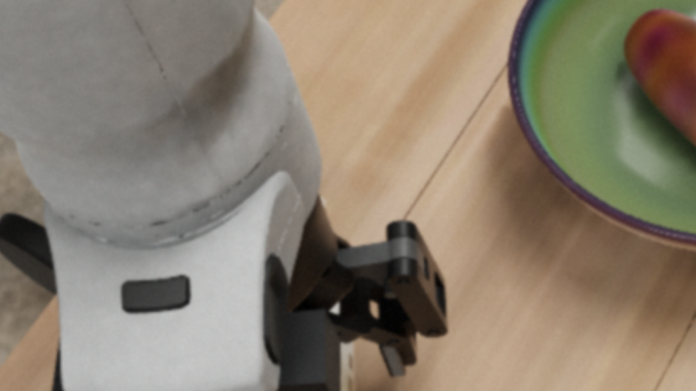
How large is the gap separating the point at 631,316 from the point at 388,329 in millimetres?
138

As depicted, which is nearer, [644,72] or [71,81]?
[71,81]

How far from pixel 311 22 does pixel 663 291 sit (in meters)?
0.27

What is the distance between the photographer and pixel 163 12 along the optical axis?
0.820 feet

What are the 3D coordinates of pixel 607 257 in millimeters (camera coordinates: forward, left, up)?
(531, -130, -31)

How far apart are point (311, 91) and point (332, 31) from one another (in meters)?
0.05

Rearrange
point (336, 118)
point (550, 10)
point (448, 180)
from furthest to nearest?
point (336, 118) → point (448, 180) → point (550, 10)

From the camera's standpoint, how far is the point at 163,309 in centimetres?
31.1

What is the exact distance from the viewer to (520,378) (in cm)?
50.6

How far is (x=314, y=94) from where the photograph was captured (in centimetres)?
62.2

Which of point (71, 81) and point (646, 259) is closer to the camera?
point (71, 81)

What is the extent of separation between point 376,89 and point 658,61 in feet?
0.56

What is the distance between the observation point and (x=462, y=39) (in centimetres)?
62.2

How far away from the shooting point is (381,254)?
0.41 meters

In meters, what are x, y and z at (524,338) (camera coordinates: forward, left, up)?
(0.516, -0.086, -0.070)

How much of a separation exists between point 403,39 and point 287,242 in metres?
0.32

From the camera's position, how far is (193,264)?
312 millimetres

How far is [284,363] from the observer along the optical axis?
326 millimetres

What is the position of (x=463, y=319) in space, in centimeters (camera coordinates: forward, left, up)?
(52.8, -5.8, -6.2)

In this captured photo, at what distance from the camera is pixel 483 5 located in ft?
2.07

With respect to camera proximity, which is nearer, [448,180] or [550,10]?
[550,10]

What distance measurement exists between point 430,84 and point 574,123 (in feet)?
0.36

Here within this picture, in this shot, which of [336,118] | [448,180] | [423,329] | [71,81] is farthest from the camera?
[336,118]
